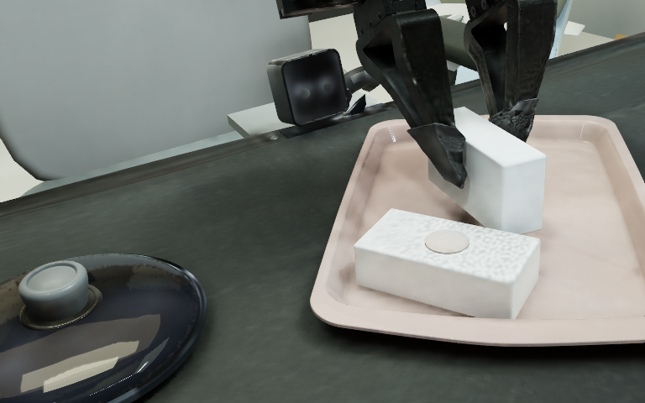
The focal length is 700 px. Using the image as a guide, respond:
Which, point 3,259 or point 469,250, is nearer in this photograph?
point 469,250

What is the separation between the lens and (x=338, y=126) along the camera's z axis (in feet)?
1.608

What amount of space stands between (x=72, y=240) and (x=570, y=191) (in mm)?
269

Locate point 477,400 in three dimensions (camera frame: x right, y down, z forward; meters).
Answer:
(0.055, 0.071, 0.250)

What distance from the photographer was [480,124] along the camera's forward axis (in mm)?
331

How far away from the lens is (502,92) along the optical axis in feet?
1.106

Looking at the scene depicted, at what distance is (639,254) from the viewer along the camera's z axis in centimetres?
31.2

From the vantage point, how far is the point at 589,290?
0.969 feet

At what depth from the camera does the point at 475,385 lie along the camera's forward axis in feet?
0.840

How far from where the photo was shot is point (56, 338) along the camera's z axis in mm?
274

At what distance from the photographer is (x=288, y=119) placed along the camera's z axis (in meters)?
0.476

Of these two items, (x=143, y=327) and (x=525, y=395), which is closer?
(x=525, y=395)

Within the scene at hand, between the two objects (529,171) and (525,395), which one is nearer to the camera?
(525,395)

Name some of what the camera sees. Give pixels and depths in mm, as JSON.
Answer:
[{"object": "white rectangular block", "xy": [401, 249], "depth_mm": 297}]

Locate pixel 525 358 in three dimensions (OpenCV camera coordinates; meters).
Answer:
(0.077, 0.060, 0.267)

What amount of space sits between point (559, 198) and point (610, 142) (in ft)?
0.205

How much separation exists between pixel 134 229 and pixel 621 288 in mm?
247

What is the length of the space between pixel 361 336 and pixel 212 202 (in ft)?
0.501
